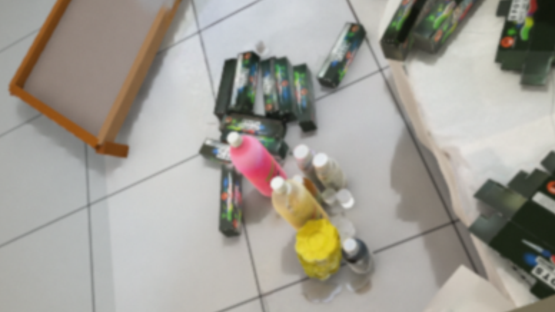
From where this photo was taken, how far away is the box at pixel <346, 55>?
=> 1.30m
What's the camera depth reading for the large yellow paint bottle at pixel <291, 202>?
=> 1.01m
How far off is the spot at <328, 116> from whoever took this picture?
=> 1.27m
